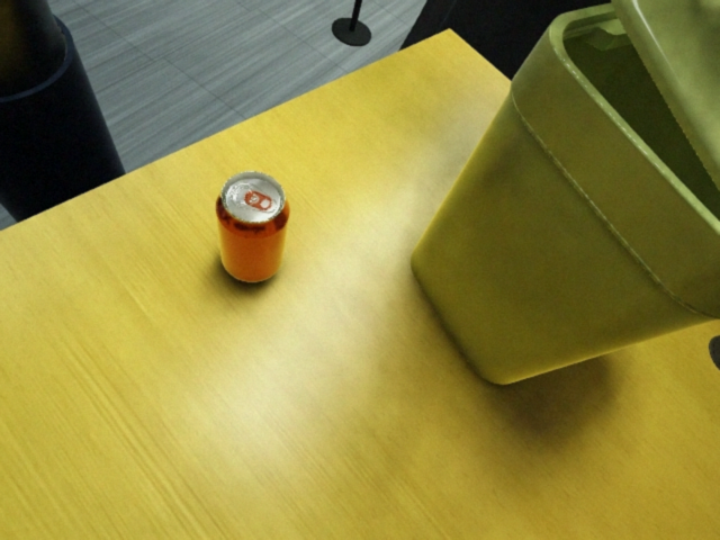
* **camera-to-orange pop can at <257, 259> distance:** 398 mm
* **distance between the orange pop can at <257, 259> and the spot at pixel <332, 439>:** 184 mm
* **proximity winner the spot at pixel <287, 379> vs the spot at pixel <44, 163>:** the spot at pixel <287, 379>
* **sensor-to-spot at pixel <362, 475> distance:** 391 mm
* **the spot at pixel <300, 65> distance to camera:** 1705 mm
